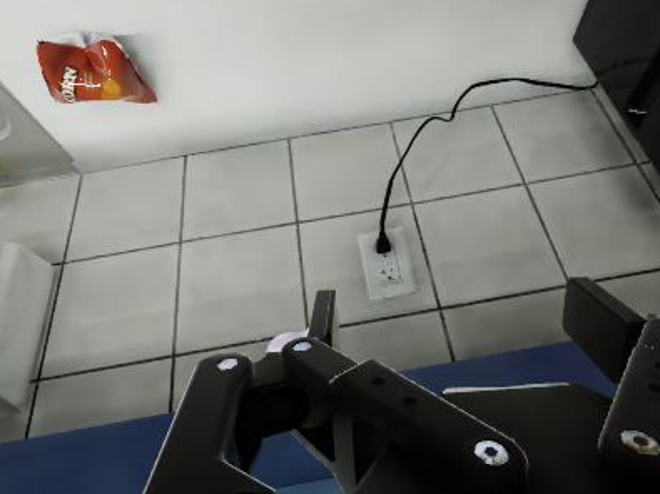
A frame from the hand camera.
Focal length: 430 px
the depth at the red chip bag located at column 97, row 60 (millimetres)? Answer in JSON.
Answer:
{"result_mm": 650}
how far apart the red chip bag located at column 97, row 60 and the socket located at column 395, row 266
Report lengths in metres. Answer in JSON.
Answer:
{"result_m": 0.518}
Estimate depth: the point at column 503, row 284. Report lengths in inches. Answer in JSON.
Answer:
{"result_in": 25.1}
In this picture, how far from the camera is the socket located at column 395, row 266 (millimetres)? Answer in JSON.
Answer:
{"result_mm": 673}
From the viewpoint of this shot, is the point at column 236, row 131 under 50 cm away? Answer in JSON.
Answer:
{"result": false}
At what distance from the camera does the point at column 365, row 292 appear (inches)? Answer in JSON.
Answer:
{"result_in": 26.2}
